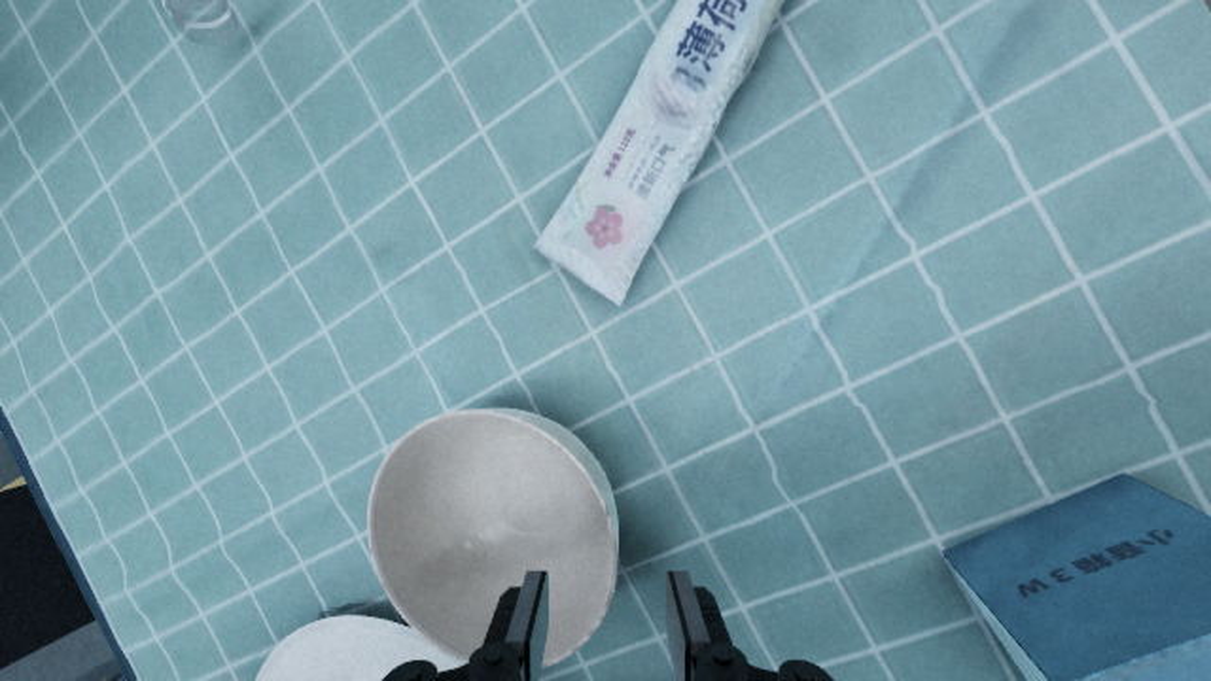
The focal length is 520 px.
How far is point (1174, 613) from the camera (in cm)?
14.9
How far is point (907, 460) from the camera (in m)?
0.229
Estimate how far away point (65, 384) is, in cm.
35.5
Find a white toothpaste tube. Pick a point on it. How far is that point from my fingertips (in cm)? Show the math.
Where the fingertips would meet: pixel (607, 606), depth: about 16.7 cm
White toothpaste tube: pixel (625, 156), depth: about 23.4 cm
Forward = object depth - fingertip depth = 23.4 - 16.7 = 6.7 cm
Right of the fingertips: about 0.8 cm
Down from the fingertips: about -17.0 cm
Distance = sqrt(forward^2 + right^2 + down^2) = sqrt(6.7^2 + 0.8^2 + (-17.0)^2) = 18.3 cm
